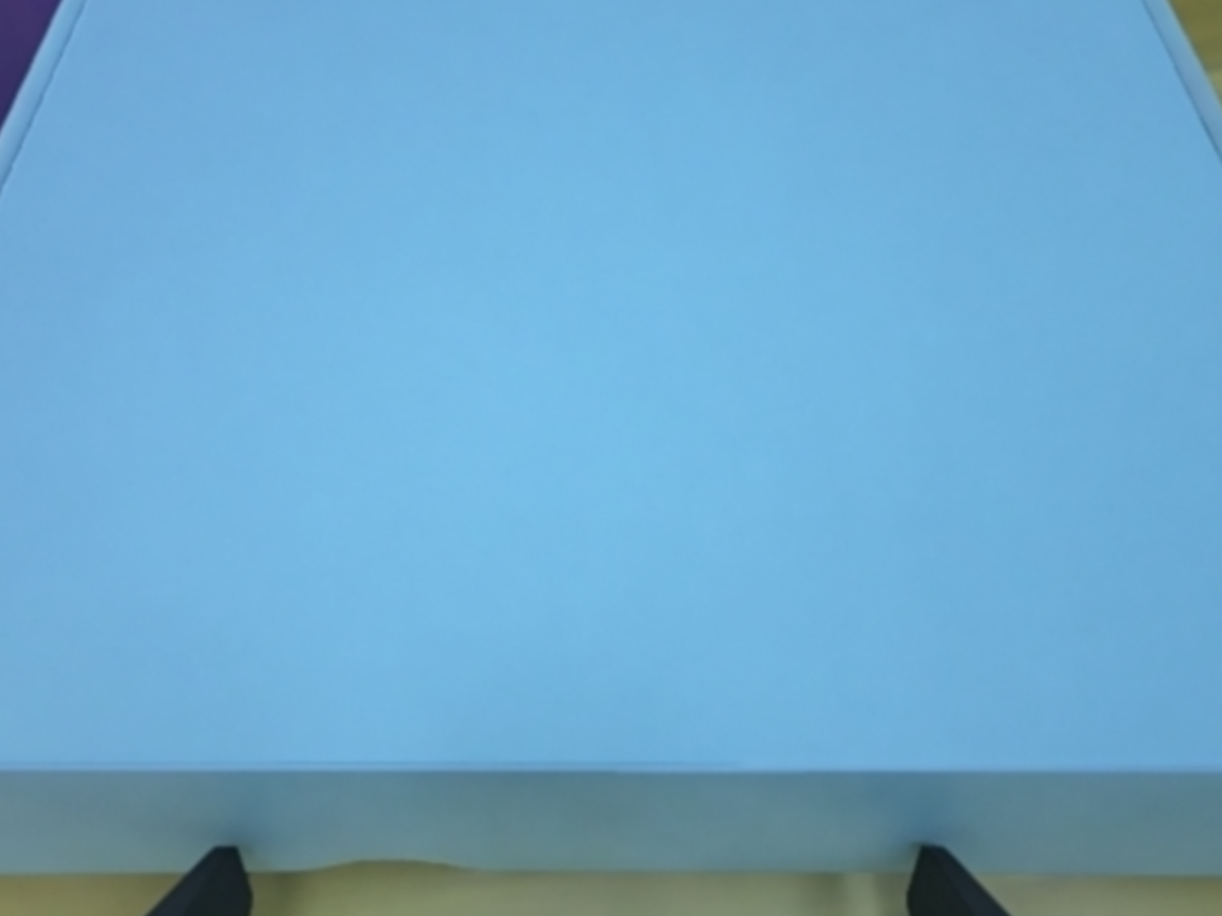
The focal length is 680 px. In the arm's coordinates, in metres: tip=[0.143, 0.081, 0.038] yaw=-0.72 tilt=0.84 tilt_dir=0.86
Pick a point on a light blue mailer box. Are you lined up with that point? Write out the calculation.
Light blue mailer box: pixel (868, 336)
Spot straight below the gripper: (580, 860)
Error right in the picture ≈ 0.045 m
Error up in the picture ≈ 0.074 m
Picture right, in the arm's axes = (cos(yaw), sin(yaw)) = (cos(-0.72), sin(-0.72)) = (0.752, -0.659)
Picture up, in the arm's axes = (-sin(yaw), cos(yaw)) = (0.659, 0.752)
Move = error right × picture right + error up × picture up = 0.045 × (0.752, -0.659) + 0.074 × (0.659, 0.752) = (0.083, 0.026) m
Target = tip + move = (0.143, 0.081) + (0.083, 0.026) = (0.226, 0.107) m
Length of the move = √(0.083² + 0.026²) = 0.087 m
Lined up (within 0.02 m)? 0.087 ≥ 0.02, so no
